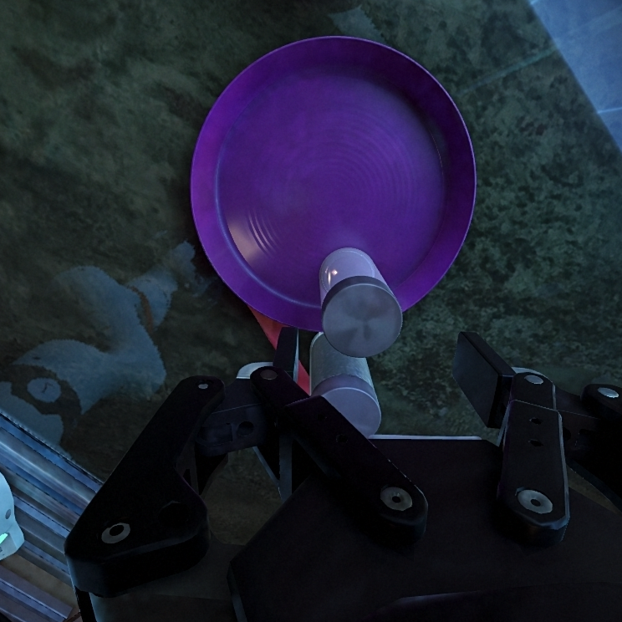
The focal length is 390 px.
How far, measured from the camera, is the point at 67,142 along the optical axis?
26.2 centimetres

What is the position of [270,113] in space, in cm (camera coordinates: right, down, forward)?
(-2.6, -12.9, 25.3)

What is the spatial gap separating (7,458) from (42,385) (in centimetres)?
10.1

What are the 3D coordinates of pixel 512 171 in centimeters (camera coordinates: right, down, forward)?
(13.9, -9.6, 26.8)

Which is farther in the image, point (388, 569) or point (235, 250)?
point (235, 250)

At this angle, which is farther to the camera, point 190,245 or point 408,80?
point 190,245

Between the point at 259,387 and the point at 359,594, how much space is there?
0.197 ft

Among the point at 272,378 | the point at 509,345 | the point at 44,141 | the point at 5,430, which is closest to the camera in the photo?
the point at 272,378

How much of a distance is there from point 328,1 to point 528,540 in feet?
0.925

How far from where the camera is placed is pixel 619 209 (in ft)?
0.908

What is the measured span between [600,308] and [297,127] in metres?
0.269

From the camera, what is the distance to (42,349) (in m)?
0.318

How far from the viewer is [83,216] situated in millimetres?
280

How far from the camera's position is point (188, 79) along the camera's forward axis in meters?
0.248

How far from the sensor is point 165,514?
7.4 centimetres

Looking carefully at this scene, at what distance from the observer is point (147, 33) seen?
0.240 meters

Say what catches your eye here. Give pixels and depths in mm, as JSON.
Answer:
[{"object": "clear spice jar", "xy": [346, 257], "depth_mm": 255}, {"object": "purple plate", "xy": [344, 141], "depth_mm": 258}]

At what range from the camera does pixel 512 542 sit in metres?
0.071
